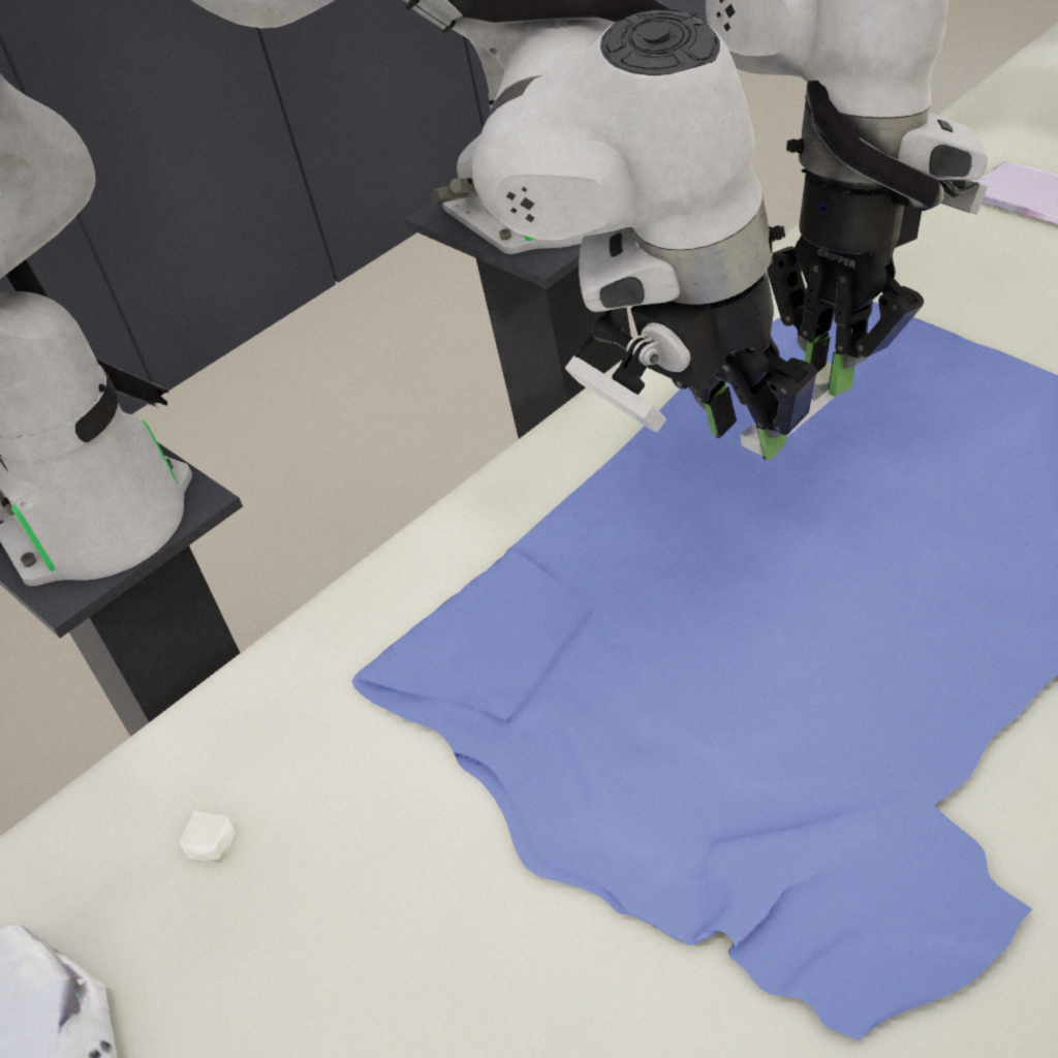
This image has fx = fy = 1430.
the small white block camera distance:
41.7 in
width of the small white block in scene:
1.4 in
